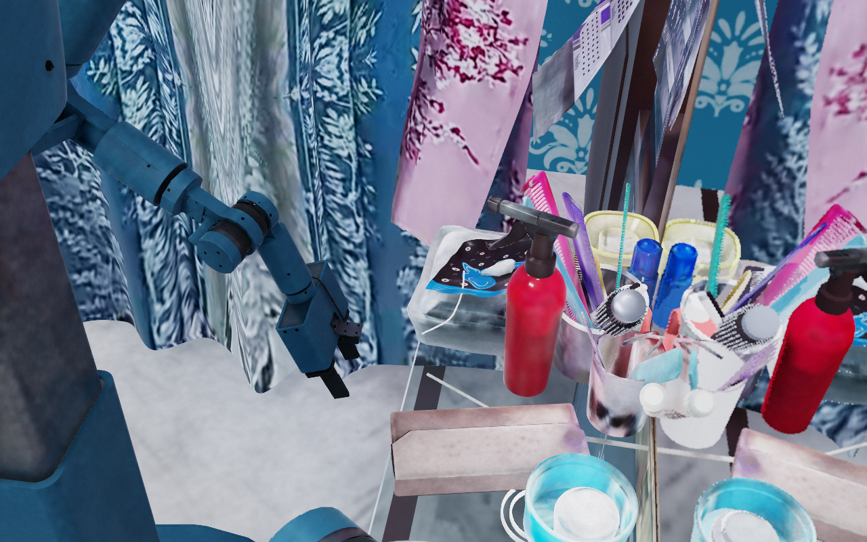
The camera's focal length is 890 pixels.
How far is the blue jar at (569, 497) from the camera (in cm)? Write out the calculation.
Physical span ~ 11.5 cm
Endpoints: (514, 497), (636, 497)
Apparent span = 636 - 514 = 122 px
Depth = focal length * physical span / apparent span = 890 * 11.5 / 122 = 83.9 cm
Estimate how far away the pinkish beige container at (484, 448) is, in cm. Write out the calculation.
Physical span ~ 18.5 cm
Endpoints: (390, 454), (587, 443)
Apparent span = sqrt((587 - 390)**2 + (454 - 443)**2) = 197 px
Depth = focal length * physical span / apparent span = 890 * 18.5 / 197 = 83.6 cm
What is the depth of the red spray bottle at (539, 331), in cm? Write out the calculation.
Physical span ~ 5.2 cm
Endpoints: (505, 327), (558, 334)
Apparent span = sqrt((558 - 505)**2 + (334 - 327)**2) = 53 px
Depth = focal length * physical span / apparent span = 890 * 5.2 / 53 = 87.3 cm
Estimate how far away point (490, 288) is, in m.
0.950
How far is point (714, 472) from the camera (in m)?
0.602
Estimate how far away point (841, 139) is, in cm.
42.7
